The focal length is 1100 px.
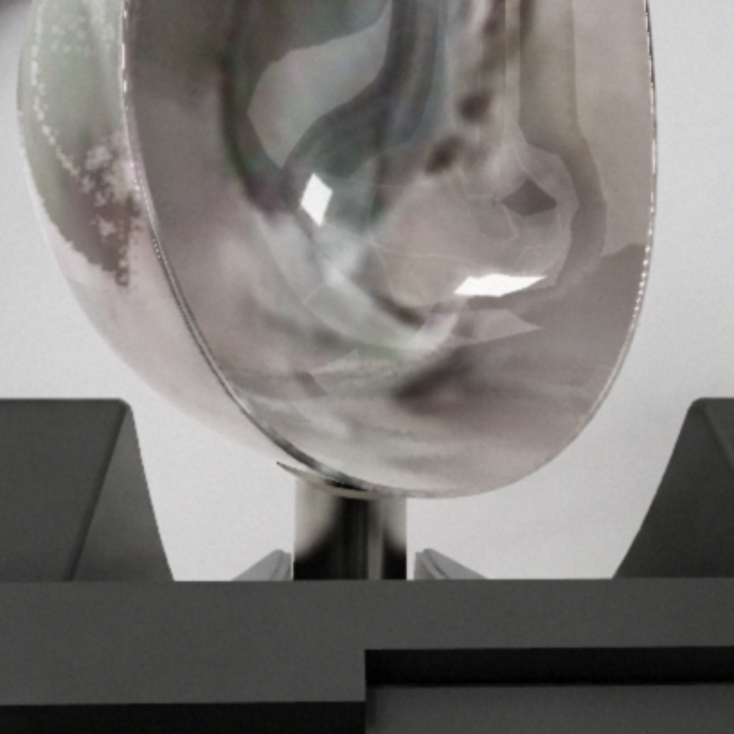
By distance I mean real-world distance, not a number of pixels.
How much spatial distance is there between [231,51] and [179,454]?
161mm

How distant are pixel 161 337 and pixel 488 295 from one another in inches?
3.09

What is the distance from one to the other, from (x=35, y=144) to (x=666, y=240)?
0.777ft

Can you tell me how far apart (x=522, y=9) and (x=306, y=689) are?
0.161m

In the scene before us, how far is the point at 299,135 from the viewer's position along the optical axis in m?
0.170

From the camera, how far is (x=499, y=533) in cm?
28.2

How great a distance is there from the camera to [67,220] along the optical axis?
0.114 meters

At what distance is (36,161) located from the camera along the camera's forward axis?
0.381 feet

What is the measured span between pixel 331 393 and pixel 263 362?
0.44 inches

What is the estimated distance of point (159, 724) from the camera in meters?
0.038

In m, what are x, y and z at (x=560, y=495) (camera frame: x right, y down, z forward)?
(0.049, 0.032, 0.285)

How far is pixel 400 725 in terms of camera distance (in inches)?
1.53

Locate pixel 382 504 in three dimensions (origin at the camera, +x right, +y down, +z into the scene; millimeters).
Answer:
(2, 18, 147)

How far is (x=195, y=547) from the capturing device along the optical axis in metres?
0.288

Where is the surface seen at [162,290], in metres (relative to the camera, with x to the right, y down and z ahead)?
(-0.019, -0.007, 0.105)

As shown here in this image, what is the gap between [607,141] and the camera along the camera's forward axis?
171 millimetres

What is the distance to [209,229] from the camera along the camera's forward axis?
160 mm

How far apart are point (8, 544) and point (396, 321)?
135 mm
